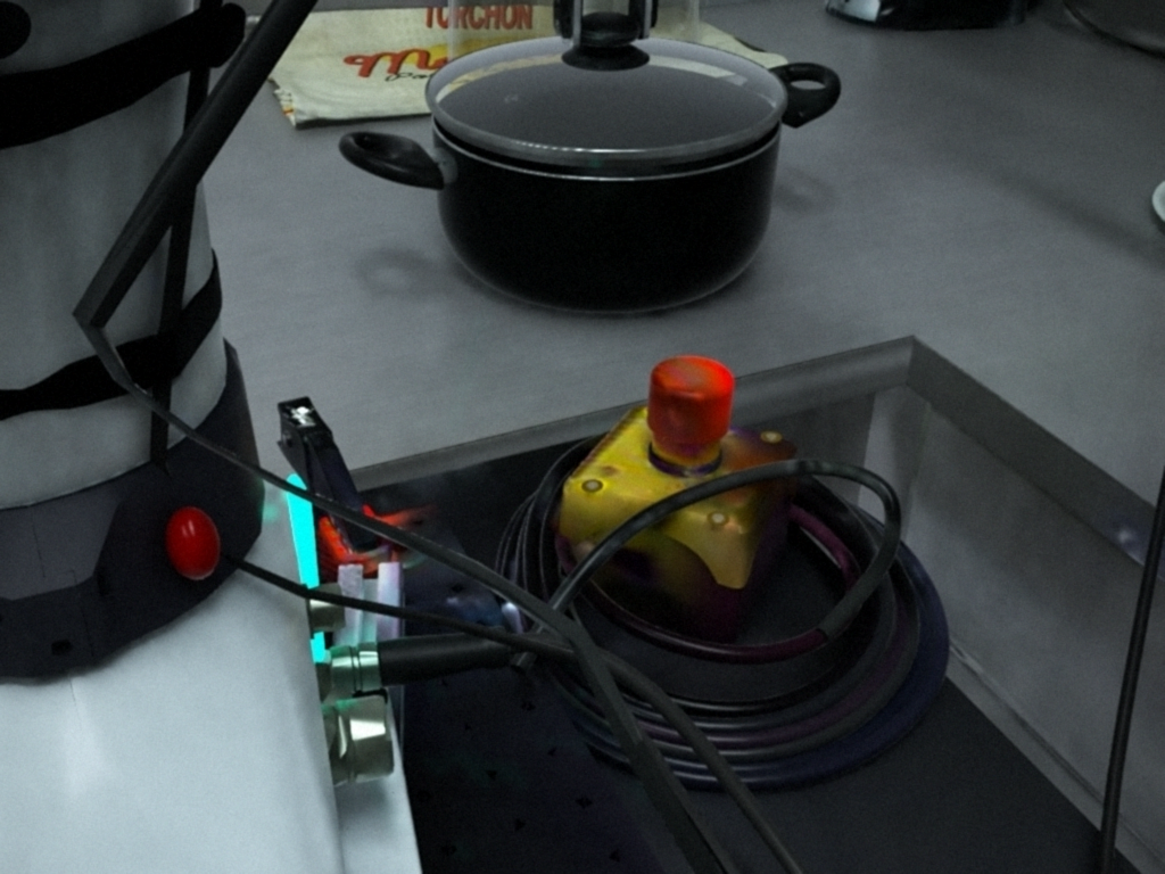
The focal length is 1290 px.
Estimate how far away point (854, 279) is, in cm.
92.4
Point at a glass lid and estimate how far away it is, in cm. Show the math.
Location: (556, 102)
Opposite edges: (424, 89), (786, 89)
Size in pixels = 786 − 424 = 362 px
Physical size ≈ 24.5 cm
Distance = focal length × physical size / size in pixels = 1290 × 24.5 / 362 = 87.3 cm
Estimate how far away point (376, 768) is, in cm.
34.7
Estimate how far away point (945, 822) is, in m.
0.465
